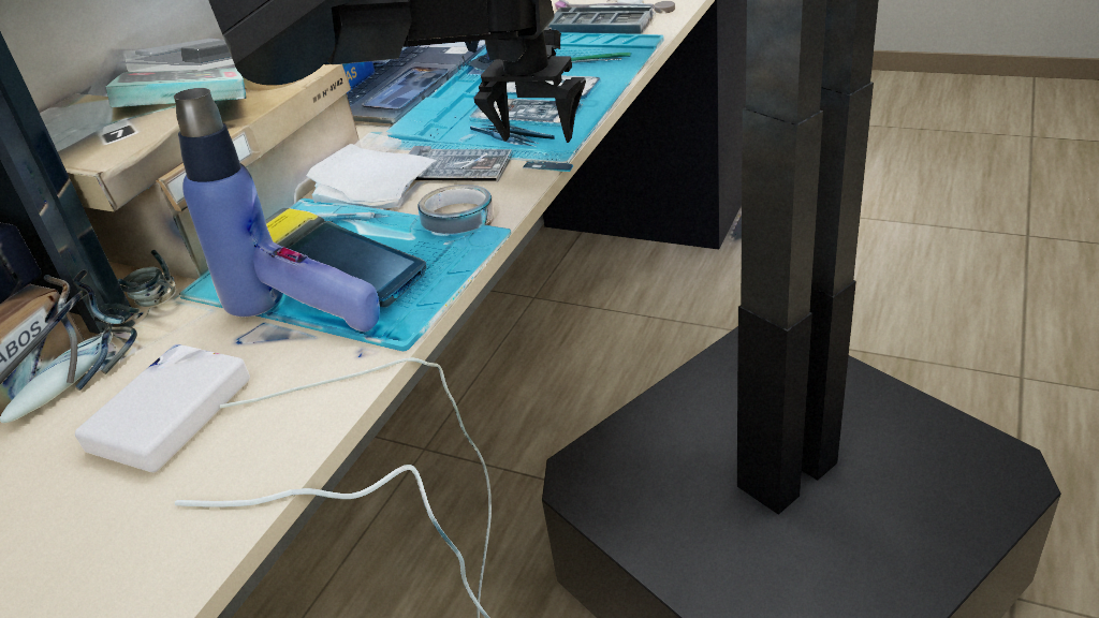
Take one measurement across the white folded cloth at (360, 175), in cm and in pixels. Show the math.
Actual size ≈ 14.6 cm
Edges: (309, 170), (412, 181)
Size in the image = √((412 − 309)² + (181 − 170)²) = 104 px
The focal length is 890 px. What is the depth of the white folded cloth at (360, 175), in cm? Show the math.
Distance = focal length × actual size ÷ size in the image = 890 × 14.6 ÷ 104 = 124.9 cm
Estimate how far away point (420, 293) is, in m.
0.99
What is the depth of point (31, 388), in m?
0.90
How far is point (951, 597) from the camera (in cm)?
118.2
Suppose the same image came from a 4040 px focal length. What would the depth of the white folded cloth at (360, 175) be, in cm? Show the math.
Distance = focal length × actual size ÷ size in the image = 4040 × 14.6 ÷ 104 = 567.2 cm
